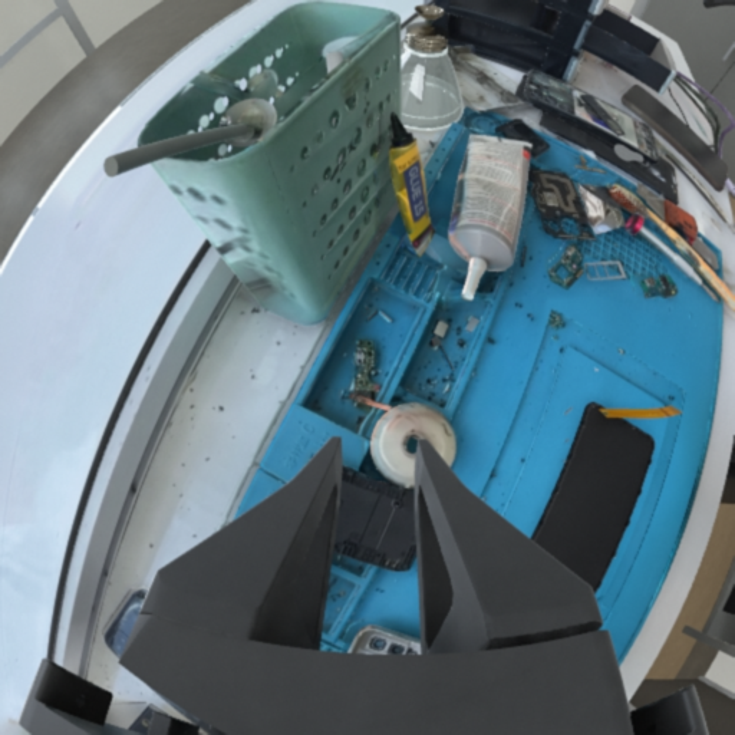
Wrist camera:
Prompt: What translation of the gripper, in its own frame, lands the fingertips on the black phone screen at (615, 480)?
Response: right: 160 mm, then down: 83 mm, then forward: 55 mm

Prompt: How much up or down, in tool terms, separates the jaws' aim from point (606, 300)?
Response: up: 10 mm

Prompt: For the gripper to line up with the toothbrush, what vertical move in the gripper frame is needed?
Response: up: 43 mm

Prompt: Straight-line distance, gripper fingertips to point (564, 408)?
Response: 157 mm

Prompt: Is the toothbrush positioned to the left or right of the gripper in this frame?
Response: right

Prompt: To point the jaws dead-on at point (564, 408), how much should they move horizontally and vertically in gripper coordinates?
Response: right: 120 mm, then down: 48 mm

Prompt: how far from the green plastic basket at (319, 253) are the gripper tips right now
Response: 110 mm

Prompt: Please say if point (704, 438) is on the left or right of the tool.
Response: right

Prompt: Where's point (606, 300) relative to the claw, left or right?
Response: right

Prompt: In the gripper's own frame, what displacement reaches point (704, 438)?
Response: right: 264 mm, then down: 70 mm, then forward: 74 mm

